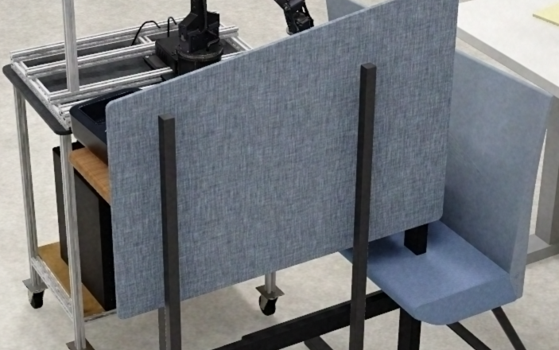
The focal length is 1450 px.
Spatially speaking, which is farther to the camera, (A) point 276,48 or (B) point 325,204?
(B) point 325,204

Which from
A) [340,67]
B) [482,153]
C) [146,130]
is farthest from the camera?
[482,153]

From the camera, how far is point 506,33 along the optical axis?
129.21 inches

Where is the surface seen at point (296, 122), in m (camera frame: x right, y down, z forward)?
(0.031, -0.092, 2.566)

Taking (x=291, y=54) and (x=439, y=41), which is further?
(x=439, y=41)

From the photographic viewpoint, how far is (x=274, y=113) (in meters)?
2.530

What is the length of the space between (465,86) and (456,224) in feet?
0.974

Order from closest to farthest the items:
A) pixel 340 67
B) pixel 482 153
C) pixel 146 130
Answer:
1. pixel 146 130
2. pixel 340 67
3. pixel 482 153

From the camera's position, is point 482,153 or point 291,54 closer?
point 291,54

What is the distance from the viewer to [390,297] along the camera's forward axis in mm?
2933

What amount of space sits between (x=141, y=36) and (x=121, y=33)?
0.196 feet

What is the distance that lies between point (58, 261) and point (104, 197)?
77.2cm

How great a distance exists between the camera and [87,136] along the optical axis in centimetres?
281.5

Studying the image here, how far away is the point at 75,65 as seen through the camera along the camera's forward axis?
9.951 ft

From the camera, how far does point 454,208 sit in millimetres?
2960

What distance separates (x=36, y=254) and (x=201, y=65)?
2.359 ft

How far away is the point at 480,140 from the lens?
284.5cm

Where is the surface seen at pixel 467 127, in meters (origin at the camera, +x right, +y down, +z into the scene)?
(0.372, -0.093, 2.870)

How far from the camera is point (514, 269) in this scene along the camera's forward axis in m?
2.845

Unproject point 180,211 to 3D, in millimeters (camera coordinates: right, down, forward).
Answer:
(-172, 63, 2517)

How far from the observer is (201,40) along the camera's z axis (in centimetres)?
307.9

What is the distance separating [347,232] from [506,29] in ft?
2.644

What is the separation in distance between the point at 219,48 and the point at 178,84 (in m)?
0.708
